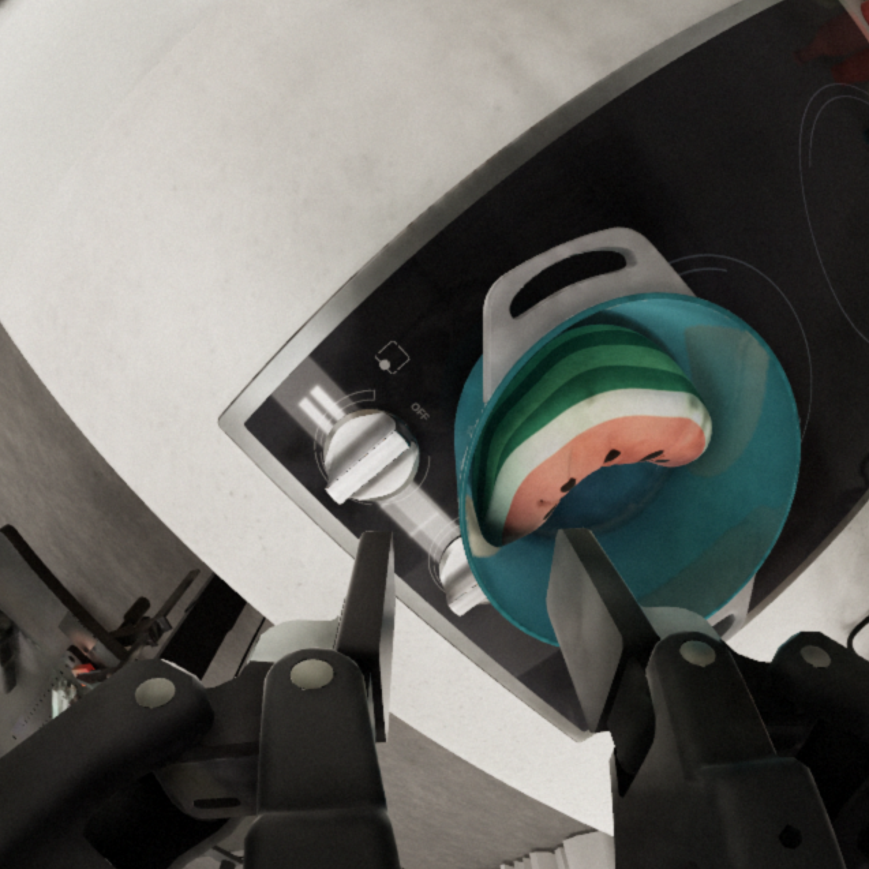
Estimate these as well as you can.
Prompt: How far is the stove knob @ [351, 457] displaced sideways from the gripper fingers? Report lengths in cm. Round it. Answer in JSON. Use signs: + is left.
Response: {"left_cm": 4}

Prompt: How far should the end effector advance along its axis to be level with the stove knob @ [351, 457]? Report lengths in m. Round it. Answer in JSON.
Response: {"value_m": 0.10}

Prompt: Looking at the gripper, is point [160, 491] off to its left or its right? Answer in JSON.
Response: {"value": "left"}

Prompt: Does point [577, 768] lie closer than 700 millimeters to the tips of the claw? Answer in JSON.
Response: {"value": true}

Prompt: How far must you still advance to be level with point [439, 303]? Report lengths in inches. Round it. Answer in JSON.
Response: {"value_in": 4}

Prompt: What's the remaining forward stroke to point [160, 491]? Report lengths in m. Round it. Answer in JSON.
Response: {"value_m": 0.11}

